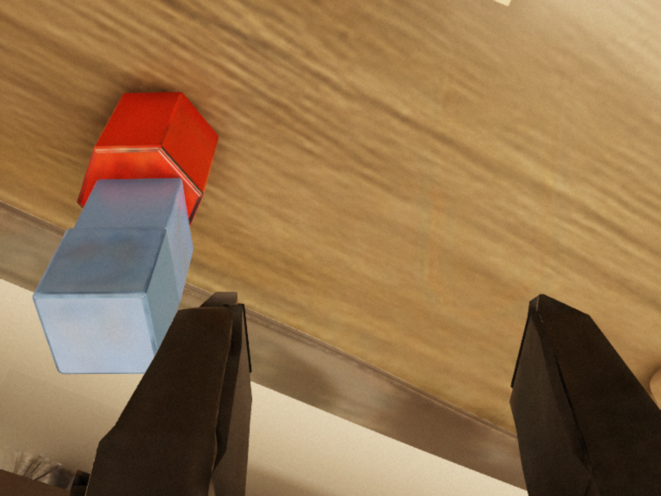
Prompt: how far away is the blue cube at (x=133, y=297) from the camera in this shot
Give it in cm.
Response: 17.8 cm

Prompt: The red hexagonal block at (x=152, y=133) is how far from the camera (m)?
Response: 0.226 m

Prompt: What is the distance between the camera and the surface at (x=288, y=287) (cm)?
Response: 30.7 cm

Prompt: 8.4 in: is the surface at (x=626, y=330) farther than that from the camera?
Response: Yes

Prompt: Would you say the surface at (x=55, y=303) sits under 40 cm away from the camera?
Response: Yes

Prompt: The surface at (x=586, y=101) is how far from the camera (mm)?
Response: 255 mm

